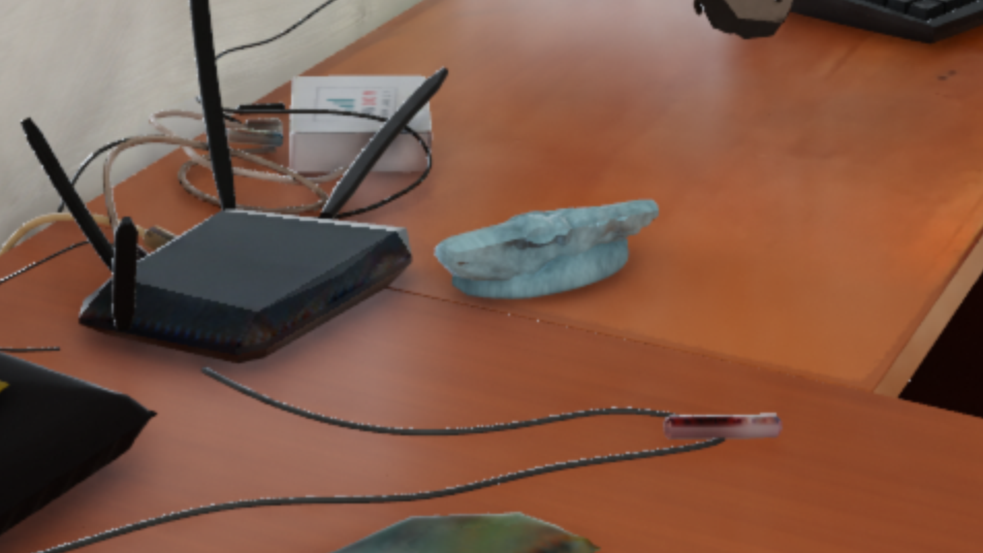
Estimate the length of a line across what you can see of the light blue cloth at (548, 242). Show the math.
Real span ~ 4.7 cm
Opposite edges: (544, 212), (557, 292)
Span in the image = sqrt((557 - 544)**2 + (292 - 212)**2) = 81 px
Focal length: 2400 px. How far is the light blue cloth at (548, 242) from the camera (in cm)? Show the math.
Distance from the camera = focal length * real span / span in the image = 2400 * 4.7 / 81 = 139.3 cm
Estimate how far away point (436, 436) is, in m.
1.21
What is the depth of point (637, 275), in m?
1.41
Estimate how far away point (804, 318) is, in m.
1.35
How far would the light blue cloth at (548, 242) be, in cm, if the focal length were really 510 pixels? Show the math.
Distance from the camera = focal length * real span / span in the image = 510 * 4.7 / 81 = 29.6 cm
